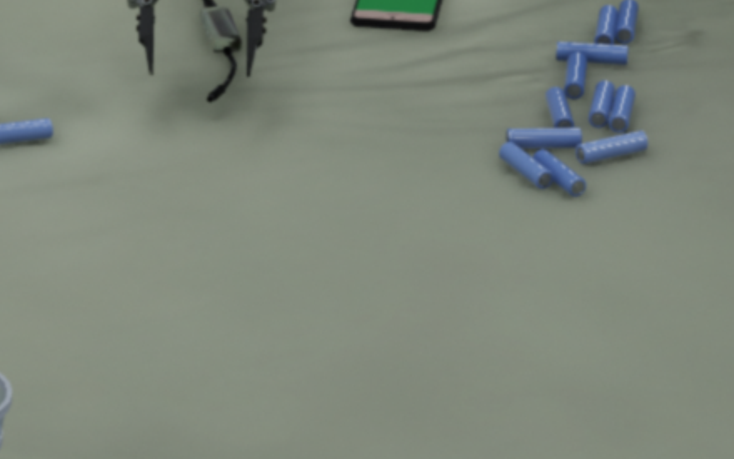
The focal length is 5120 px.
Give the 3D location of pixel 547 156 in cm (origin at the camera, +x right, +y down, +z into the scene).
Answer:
(15.8, -6.4, 446.2)

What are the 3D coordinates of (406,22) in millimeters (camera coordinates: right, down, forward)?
(36, -191, 4732)

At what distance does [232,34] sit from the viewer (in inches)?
184.59

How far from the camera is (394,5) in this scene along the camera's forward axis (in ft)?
15.628

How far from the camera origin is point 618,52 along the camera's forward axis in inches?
183.84

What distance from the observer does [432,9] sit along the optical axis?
4.758m

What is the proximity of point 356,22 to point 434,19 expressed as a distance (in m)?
0.073

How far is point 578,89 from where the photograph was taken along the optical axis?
4.605 meters

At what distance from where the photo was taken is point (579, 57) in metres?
4.650

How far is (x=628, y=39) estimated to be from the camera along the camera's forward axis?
15.482 ft

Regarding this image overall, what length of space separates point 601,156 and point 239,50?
38.9 centimetres

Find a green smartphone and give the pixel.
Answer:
[417, 2]

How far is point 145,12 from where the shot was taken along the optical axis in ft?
14.778
